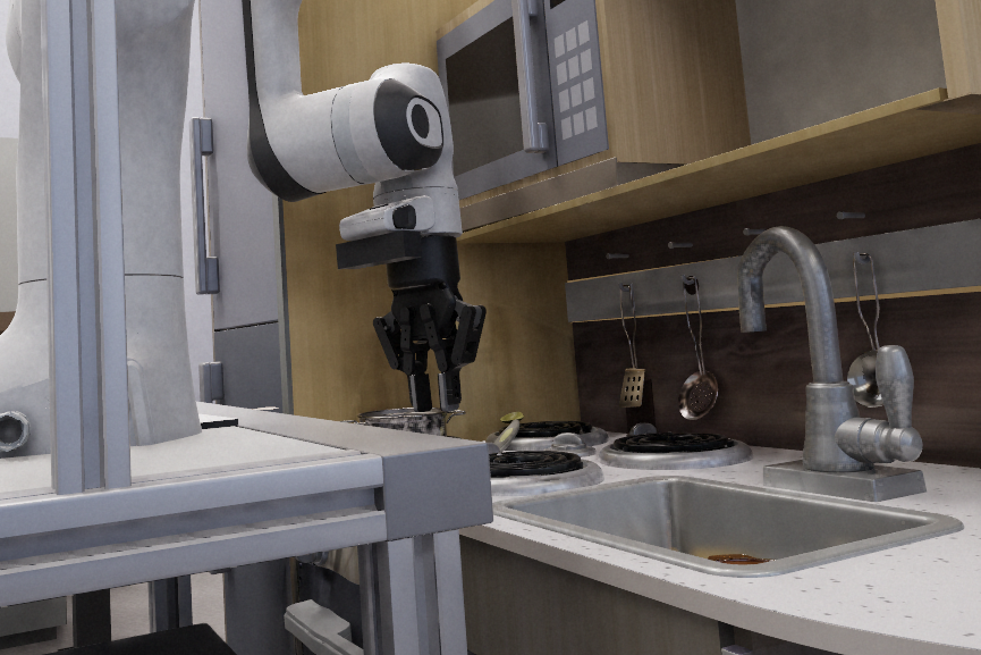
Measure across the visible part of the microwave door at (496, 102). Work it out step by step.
Actual span ≈ 20.2 cm
Edges: (488, 4), (504, 184)
Span in pixels = sqrt((504 - 488)^2 + (184 - 4)^2) = 181 px
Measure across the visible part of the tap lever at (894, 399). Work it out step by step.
Actual span ≈ 5.5 cm
Edges: (894, 345), (894, 429)
Span in pixels = 429 - 345 = 84 px
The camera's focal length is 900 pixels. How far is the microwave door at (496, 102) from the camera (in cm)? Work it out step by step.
Depth = focal length * actual span / span in pixels = 900 * 20.2 / 181 = 100.4 cm
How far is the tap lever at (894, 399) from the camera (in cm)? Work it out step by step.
Depth = focal length * actual span / span in pixels = 900 * 5.5 / 84 = 58.9 cm
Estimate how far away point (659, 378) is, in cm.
99.6
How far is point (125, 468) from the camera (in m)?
0.38
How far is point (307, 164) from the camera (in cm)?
84.2
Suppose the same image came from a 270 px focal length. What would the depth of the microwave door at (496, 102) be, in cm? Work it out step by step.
Depth = focal length * actual span / span in pixels = 270 * 20.2 / 181 = 30.1 cm
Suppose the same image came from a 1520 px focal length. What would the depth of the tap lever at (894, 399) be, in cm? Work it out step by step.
Depth = focal length * actual span / span in pixels = 1520 * 5.5 / 84 = 99.5 cm
